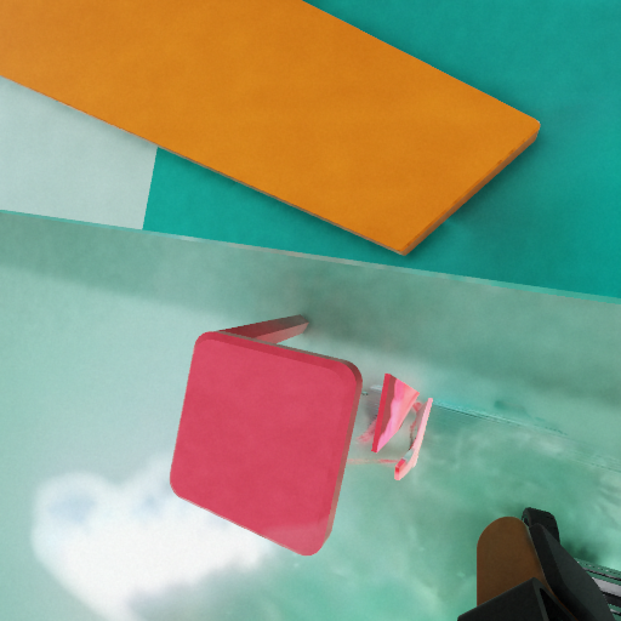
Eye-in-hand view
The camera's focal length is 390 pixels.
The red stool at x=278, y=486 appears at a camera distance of 51.5 cm.
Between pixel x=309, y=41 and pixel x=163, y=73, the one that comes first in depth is pixel x=309, y=41.
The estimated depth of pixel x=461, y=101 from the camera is 19.9 cm.
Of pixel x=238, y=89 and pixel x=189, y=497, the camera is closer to pixel x=238, y=89.
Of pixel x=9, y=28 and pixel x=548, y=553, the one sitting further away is pixel x=9, y=28.
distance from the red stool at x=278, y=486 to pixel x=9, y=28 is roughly 56.5 cm
